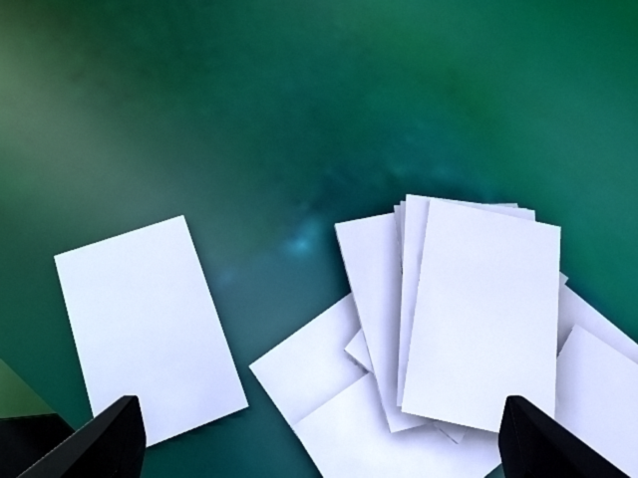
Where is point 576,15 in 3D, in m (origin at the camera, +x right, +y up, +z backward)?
(0.138, 0.120, -0.296)

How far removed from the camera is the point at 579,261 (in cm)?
24.2

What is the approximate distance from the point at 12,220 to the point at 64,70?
0.078m

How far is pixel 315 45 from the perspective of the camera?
275 millimetres

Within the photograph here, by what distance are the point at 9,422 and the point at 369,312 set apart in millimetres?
589

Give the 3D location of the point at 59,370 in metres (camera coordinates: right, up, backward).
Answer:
(-0.098, -0.050, -0.208)

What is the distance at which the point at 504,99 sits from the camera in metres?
0.271

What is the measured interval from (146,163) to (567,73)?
0.212 metres

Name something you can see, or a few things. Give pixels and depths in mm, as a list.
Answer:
- white paper slip [123, 328]: 213 mm

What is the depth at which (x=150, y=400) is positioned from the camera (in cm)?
20.4

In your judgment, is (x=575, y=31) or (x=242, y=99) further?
(x=575, y=31)

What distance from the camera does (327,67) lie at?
0.887 feet

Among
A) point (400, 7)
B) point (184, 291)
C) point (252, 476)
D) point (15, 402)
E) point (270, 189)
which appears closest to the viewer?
point (252, 476)

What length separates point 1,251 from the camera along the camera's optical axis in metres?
0.223

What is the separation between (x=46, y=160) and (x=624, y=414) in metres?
0.257

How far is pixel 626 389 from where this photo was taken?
0.698 ft

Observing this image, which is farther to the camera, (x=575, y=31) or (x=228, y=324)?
(x=575, y=31)

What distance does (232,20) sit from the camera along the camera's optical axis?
0.908 ft
